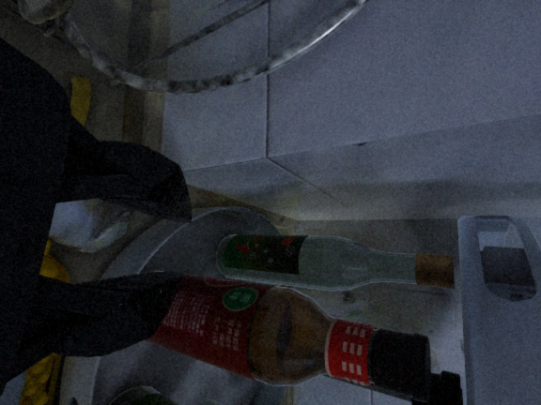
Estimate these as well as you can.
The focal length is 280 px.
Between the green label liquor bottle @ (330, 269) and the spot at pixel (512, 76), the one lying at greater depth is the green label liquor bottle @ (330, 269).
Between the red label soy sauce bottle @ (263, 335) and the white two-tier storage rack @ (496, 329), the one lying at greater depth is the red label soy sauce bottle.
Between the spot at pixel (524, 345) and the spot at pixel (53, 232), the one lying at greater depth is the spot at pixel (53, 232).
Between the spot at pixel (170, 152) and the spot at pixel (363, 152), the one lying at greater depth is the spot at pixel (170, 152).
